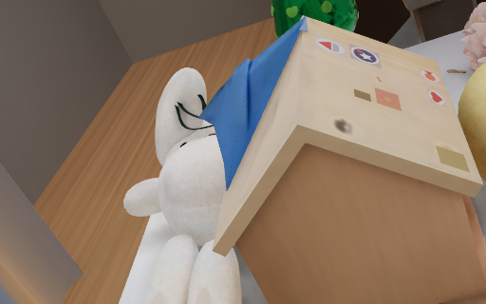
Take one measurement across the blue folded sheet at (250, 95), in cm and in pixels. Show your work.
Actual size: about 4.9 cm
Endpoints: (225, 83), (266, 103)
Apparent size = sqrt((266 - 225)^2 + (103 - 83)^2) = 46 px
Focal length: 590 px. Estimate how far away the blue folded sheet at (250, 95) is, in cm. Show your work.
Depth = focal length * actual size / apparent size = 590 * 4.9 / 46 = 62.8 cm
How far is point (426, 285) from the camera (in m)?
0.563
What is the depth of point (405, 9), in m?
2.363
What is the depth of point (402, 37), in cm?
164.6
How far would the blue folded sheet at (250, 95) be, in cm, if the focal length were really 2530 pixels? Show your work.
Depth = focal length * actual size / apparent size = 2530 * 4.9 / 46 = 269.5 cm
